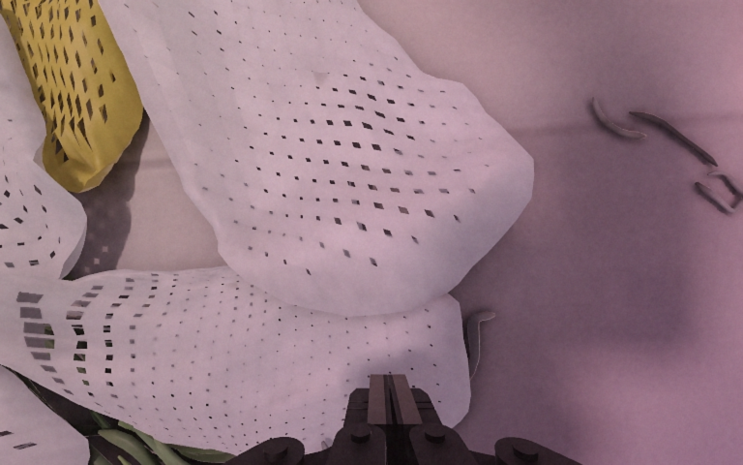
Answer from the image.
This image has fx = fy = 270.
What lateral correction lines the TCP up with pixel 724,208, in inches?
Right 11 inches.
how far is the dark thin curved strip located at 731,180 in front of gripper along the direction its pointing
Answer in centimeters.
10 centimeters.
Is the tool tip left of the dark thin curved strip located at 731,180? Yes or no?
Yes.
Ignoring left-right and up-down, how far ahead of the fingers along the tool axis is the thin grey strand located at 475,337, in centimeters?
11 centimeters.
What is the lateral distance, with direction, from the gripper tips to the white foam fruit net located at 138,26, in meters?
Left 0.15 meters.
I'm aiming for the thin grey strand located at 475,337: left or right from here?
Right.
